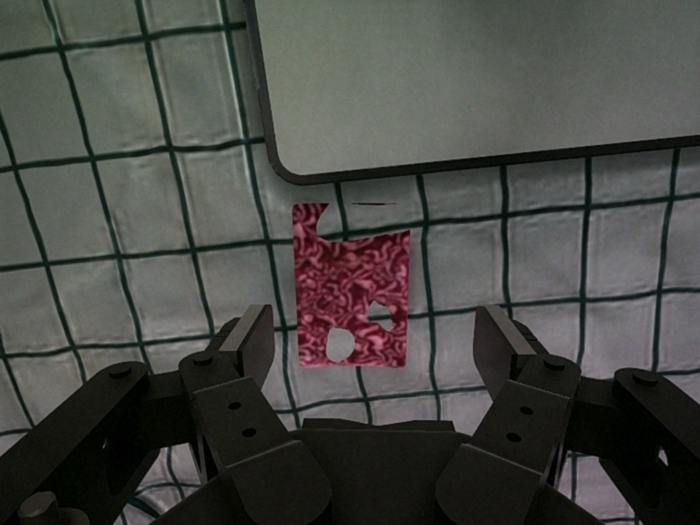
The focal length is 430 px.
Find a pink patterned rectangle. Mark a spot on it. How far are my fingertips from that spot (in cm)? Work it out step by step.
Where the fingertips would meet: pixel (373, 328), depth ≈ 15.5 cm
Pink patterned rectangle: pixel (350, 280), depth ≈ 21.5 cm
Ahead = object depth - fingertip depth = 21.5 - 15.5 = 6.0 cm
Right of the fingertips ≈ -0.8 cm
Down from the fingertips ≈ -1.5 cm
Distance = √(ahead² + right² + down²) = √(6.0² + (-0.8)² + (-1.5)²) = 6.2 cm
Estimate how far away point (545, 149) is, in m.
0.19
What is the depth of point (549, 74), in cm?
18.0
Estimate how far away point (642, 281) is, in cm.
21.2
